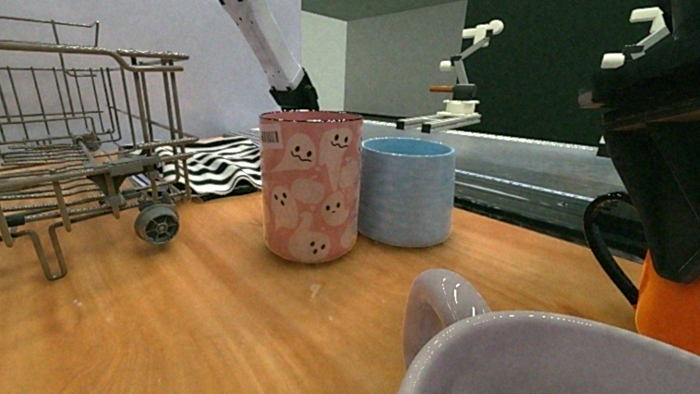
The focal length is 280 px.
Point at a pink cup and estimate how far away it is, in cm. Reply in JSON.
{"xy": [295, 214], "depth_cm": 21.8}
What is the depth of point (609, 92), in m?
0.140
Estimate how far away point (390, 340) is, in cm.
16.6
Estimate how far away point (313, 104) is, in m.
0.611
